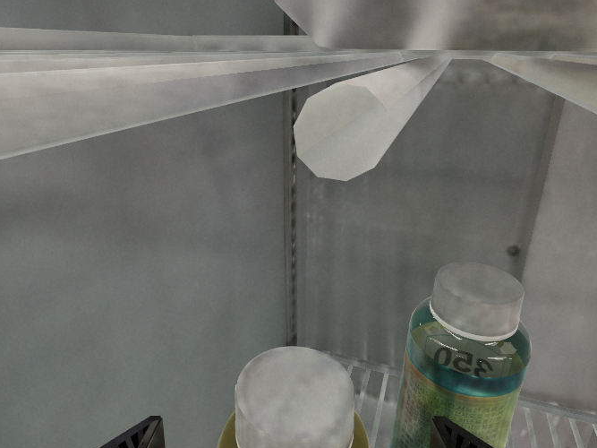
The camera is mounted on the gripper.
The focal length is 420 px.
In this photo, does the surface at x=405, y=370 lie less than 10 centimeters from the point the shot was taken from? no
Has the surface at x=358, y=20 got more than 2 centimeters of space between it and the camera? yes
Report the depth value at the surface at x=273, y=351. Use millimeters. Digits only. 149
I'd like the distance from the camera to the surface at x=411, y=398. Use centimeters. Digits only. 21.2
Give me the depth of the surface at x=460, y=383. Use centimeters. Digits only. 18.8
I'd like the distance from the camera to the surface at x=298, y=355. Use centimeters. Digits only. 14.8
